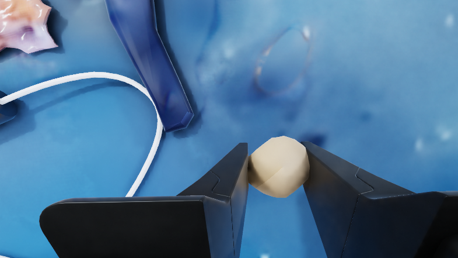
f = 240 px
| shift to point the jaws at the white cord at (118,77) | left: 10.3 centimeters and up: 1.9 centimeters |
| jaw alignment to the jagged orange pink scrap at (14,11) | left: 17.9 centimeters and up: 5.9 centimeters |
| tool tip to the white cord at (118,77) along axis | 7.6 centimeters |
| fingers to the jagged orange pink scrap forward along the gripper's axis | 10.2 centimeters |
